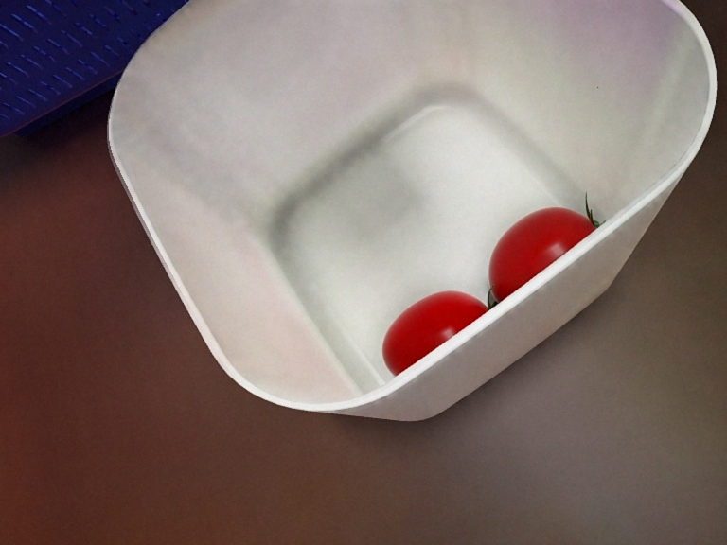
**What distance is pixel (513, 348) from the camera at?
a: 28.3 centimeters b: 3.2 centimeters c: 13.7 centimeters d: 6.6 centimeters**
c: 13.7 centimeters

**Which is further into the scene, pixel (656, 120) or pixel (421, 87)?
a: pixel (656, 120) b: pixel (421, 87)**
b: pixel (421, 87)

**Estimate the camera's range to pixel (482, 354).
a: 49.2 centimeters b: 30.2 centimeters c: 11.3 centimeters d: 18.5 centimeters**
c: 11.3 centimeters

**how far away is pixel (443, 376) from the camera in this shot
a: 4.7 centimeters b: 7.1 centimeters c: 10.8 centimeters**
c: 10.8 centimeters

**Give me the range from the camera to pixel (296, 235).
a: 21.0 centimeters b: 10.0 centimeters**
a: 21.0 centimeters

